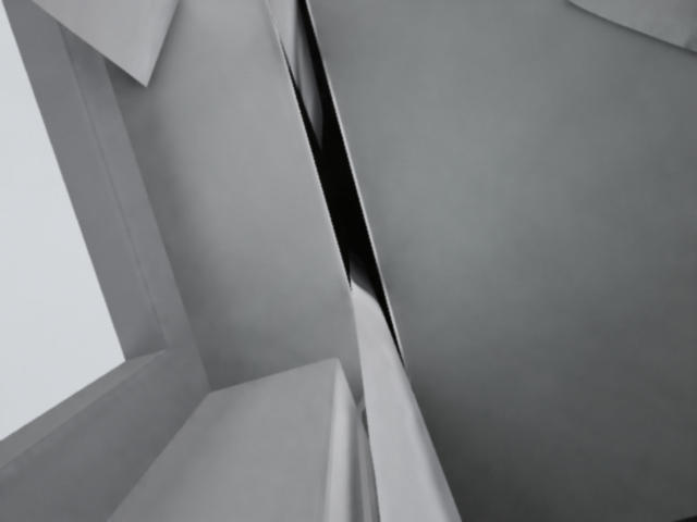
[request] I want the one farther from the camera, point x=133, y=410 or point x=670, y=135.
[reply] Point x=670, y=135.
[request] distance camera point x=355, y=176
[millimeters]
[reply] About 345mm.
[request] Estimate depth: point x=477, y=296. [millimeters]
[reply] About 352mm.
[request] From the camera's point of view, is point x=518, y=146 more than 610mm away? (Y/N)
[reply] N.
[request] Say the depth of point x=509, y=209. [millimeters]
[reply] About 345mm.
